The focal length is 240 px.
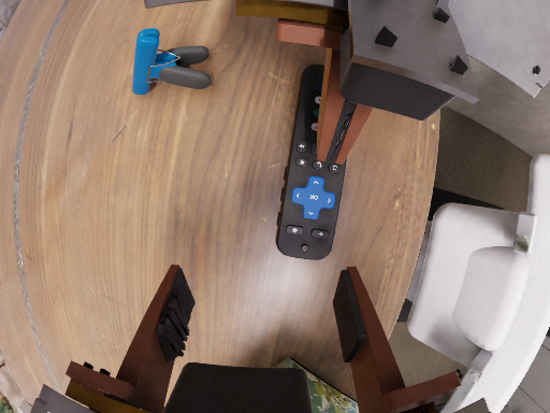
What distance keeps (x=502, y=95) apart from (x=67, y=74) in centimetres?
137.1

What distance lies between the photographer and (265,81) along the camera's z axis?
0.558ft

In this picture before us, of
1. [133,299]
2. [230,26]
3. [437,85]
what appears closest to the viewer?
[437,85]

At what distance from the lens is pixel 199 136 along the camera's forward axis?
0.175 meters

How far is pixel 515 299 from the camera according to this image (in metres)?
0.225

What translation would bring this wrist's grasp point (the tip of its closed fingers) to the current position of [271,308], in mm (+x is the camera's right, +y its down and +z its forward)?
(3, 44, 76)

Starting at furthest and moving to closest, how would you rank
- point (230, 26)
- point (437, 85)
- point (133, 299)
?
1. point (133, 299)
2. point (230, 26)
3. point (437, 85)

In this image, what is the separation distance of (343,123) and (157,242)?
0.553 ft

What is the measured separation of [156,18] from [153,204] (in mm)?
183

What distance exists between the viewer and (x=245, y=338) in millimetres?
190

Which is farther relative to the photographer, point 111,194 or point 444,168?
point 444,168

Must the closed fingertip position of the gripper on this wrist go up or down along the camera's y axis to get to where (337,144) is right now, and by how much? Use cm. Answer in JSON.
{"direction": "up", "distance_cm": 6.8}

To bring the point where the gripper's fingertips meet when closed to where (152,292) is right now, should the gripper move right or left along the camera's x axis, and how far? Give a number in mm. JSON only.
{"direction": "left", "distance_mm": 105}

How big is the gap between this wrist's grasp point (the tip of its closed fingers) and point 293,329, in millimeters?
104

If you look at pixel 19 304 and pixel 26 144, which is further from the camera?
pixel 19 304

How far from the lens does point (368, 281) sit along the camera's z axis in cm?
18.3

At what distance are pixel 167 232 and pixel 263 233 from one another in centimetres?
8.0

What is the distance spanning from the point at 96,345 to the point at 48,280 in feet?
0.327

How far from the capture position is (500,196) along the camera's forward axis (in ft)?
3.323

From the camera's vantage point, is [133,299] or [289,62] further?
[133,299]

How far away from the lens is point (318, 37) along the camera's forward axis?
0.059 meters

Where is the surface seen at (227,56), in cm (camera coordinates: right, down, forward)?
(-3.9, -12.3, 16.9)

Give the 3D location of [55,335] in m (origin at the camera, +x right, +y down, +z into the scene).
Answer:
(-0.309, 0.180, 0.202)

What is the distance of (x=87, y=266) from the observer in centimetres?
18.9

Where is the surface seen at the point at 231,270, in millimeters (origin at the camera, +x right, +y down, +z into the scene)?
(-34, 51, 184)

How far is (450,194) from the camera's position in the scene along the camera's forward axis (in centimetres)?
64.7
